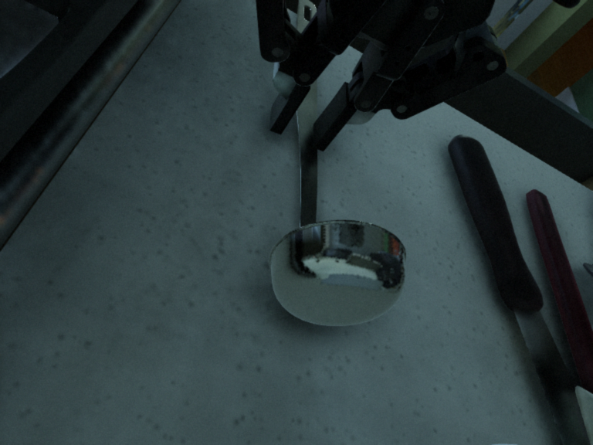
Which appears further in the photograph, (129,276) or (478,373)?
(478,373)

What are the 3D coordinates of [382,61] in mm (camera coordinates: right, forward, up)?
(41, 220, 77)

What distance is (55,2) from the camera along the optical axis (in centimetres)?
18.4

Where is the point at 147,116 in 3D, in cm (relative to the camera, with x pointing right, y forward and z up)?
(-7.5, 23.2, 5.3)

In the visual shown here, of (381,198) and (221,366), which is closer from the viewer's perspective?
(221,366)

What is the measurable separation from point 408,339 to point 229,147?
0.447ft

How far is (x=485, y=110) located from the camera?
67.5 centimetres

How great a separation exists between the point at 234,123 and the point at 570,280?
246mm

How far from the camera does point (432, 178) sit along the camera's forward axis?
0.321 metres

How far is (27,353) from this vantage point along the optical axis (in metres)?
0.153

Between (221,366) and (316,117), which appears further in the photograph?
(316,117)

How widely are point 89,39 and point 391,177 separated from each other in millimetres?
189

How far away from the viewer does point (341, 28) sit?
204 millimetres

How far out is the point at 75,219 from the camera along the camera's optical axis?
186 mm

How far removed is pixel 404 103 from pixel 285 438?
6.69 inches

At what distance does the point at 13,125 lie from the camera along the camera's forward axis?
0.156 meters

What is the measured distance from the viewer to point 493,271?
28.9cm
